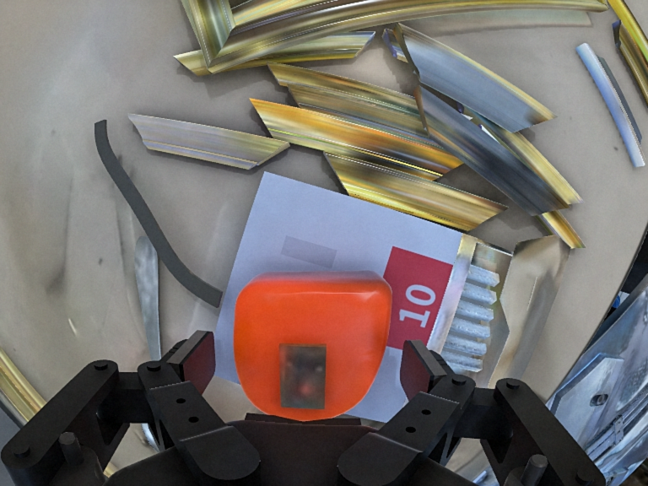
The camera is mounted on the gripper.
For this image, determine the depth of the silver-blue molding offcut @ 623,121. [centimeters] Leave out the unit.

18.3

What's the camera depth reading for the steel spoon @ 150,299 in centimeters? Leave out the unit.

19.8

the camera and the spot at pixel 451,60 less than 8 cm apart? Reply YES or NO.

NO

